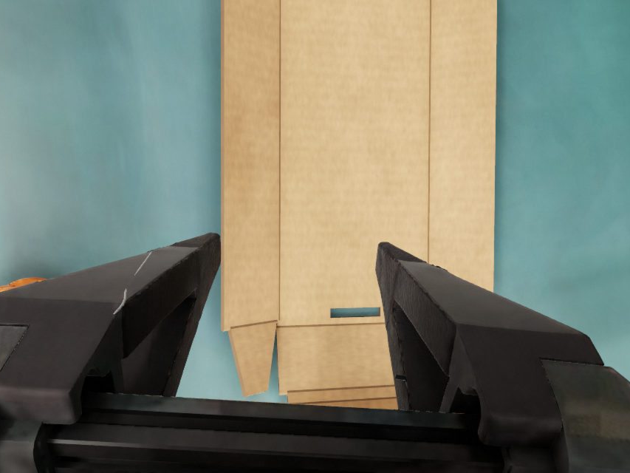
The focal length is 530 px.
Work out which of the spot at column 204, row 468 and the spot at column 204, row 40 is closer to the camera.

spot at column 204, row 468

distance from camera to the spot at column 94, row 78? Answer in meters. Number only.

0.233

Compute the norm of the vector from the spot at column 204, row 468 to the spot at column 580, row 15. Answer in meters. Number only.

0.293

How far back from the lens is the spot at column 580, row 15? Answer in meters. Number only.

0.279

Which is closer to where the photo was taken from, the spot at column 80, row 240 or the spot at column 177, row 297?

spot at column 177, row 297

Quick one: depth of the spot at column 155, row 338? Answer in meters. Number only.

0.136

